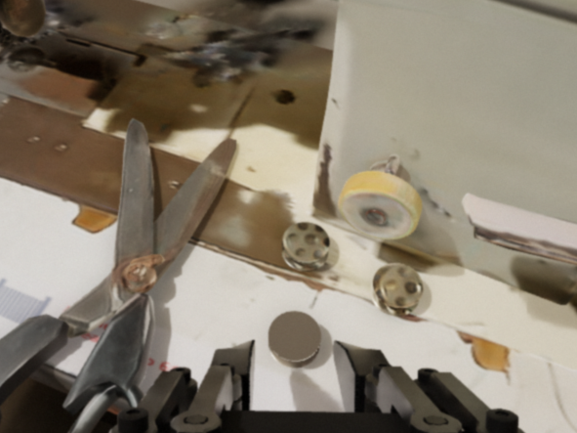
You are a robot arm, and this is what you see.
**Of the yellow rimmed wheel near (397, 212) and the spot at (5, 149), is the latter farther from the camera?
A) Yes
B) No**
A

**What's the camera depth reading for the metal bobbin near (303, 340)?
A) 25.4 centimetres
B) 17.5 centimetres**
A

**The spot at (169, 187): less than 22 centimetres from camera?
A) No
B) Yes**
A

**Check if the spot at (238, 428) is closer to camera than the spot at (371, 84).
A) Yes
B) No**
A

